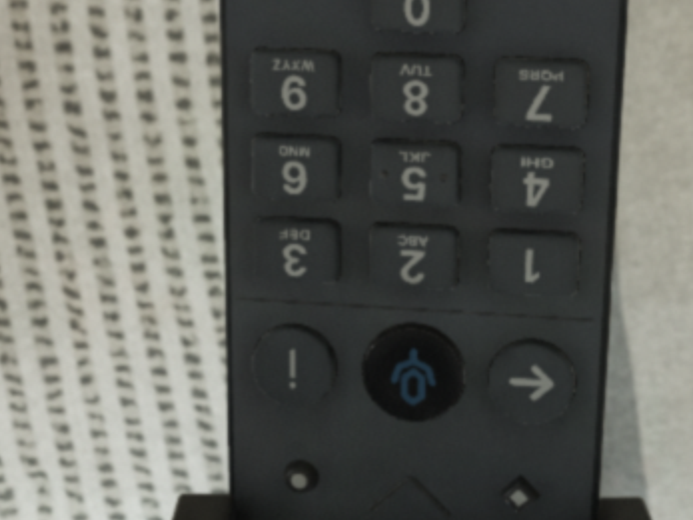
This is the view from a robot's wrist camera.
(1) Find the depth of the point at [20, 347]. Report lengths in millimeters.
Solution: approx. 283 millimeters
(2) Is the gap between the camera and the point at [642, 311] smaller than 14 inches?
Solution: yes
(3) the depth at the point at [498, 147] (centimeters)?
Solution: approx. 16.7 centimeters
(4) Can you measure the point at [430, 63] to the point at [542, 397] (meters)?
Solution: approx. 0.039 meters
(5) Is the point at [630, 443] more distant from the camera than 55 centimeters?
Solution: no
